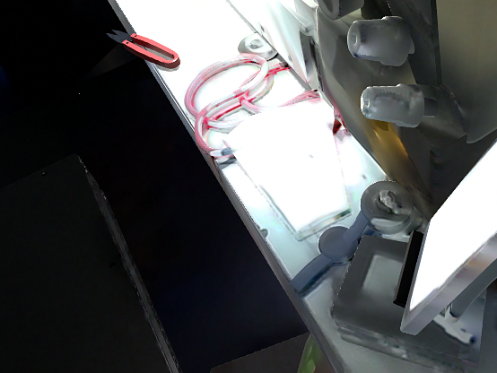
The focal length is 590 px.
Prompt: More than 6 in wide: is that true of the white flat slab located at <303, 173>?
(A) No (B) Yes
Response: A

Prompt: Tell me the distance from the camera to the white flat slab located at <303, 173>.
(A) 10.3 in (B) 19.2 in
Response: B

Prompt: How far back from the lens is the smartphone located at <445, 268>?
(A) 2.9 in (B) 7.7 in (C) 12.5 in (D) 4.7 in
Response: C

